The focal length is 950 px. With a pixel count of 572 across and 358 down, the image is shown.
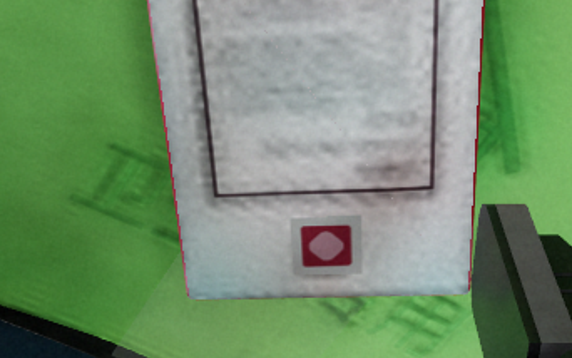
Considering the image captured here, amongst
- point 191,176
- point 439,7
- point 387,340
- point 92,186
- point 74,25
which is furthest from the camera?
point 387,340

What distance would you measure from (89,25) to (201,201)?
54mm

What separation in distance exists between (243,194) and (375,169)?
30 mm

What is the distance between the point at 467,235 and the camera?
0.705 ft

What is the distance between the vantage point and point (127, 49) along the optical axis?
234 millimetres

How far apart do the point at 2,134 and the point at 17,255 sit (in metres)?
0.04

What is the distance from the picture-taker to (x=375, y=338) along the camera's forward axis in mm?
279

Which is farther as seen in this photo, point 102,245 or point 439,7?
point 102,245

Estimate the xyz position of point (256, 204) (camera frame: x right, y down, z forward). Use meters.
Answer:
(-0.007, 0.006, 0.212)

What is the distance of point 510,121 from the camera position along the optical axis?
24.3 centimetres

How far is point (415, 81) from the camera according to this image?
0.644 feet

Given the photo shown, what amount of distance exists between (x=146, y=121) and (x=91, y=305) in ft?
0.20

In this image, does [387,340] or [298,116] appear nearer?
[298,116]

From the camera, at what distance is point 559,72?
0.774 feet

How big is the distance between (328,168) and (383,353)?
95mm

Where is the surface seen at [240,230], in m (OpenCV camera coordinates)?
(-0.010, 0.012, 0.216)

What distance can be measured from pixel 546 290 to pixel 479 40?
74 mm

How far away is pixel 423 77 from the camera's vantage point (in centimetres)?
19.6

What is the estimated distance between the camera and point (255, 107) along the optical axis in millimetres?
200

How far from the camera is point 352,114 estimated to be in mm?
200

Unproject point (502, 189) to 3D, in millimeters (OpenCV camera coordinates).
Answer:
(58, 3, 253)

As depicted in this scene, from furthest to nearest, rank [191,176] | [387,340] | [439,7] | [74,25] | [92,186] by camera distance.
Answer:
[387,340] → [92,186] → [74,25] → [191,176] → [439,7]

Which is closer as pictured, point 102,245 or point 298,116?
point 298,116
